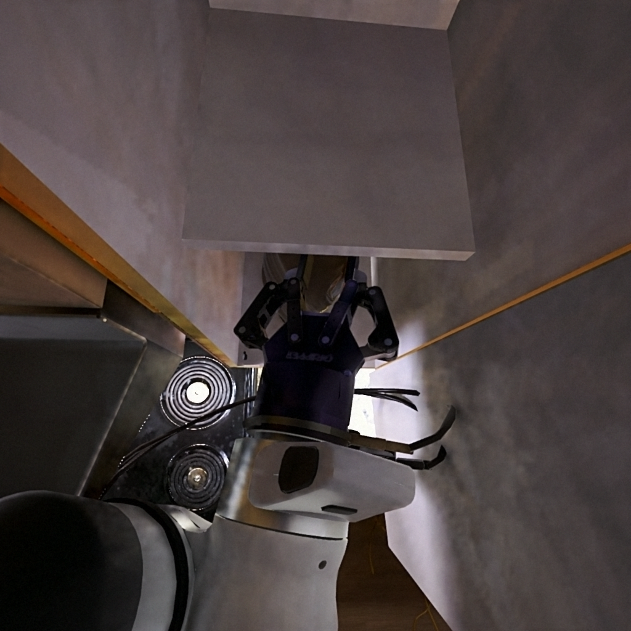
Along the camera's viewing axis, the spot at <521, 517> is 208 mm out.
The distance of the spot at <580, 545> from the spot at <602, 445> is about 55 mm.
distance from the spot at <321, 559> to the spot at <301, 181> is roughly 252 mm
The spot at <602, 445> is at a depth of 152 mm.
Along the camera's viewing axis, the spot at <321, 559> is 193 mm out.
